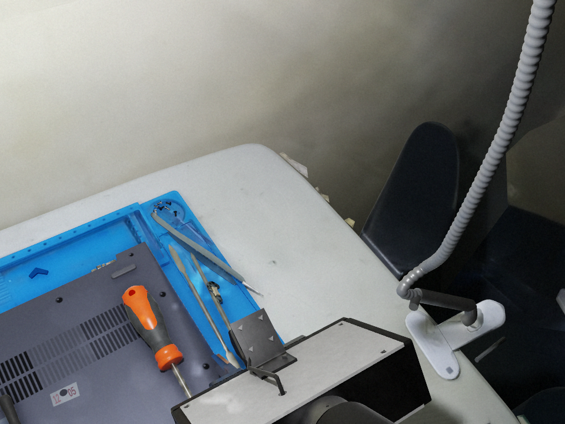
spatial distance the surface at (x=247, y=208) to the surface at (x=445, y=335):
9.8 inches
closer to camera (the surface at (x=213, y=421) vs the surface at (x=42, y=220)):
the surface at (x=213, y=421)
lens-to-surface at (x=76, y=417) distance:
18.1 inches
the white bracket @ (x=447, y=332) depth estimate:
22.2 inches
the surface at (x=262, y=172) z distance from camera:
26.4 inches
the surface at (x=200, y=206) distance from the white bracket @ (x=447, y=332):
11.5 inches
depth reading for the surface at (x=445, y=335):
22.1 inches
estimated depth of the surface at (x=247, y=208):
25.0 inches
